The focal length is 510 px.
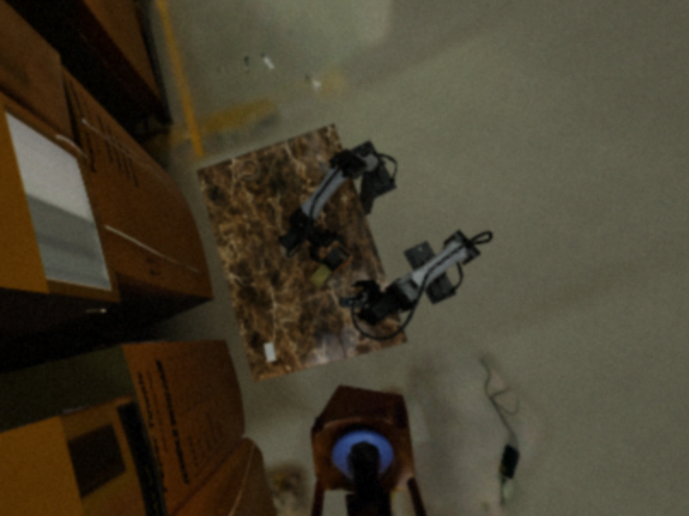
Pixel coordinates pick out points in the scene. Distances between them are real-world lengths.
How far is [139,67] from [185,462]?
6.284 ft

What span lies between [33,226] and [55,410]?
25.18 inches

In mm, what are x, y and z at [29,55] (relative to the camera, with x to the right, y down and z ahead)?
(-906, -586, 1277)

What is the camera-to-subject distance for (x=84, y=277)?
1.17m

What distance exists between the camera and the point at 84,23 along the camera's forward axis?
1.89m

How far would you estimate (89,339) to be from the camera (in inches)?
96.97

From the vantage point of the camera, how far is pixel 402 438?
228.1 cm

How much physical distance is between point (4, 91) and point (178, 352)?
3.622 ft

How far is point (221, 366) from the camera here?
2.40 meters

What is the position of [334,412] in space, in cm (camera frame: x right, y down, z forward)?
(-7.7, 67.5, 227.8)

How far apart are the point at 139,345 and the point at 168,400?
8.57 inches

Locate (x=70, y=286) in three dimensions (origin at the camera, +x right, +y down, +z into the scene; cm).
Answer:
(-64.9, 6.9, 108.4)

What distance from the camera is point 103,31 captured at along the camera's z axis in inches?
78.19

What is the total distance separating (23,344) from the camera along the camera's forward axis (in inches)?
73.59

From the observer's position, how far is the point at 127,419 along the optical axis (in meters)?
1.24

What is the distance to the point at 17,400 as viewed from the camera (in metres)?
1.34
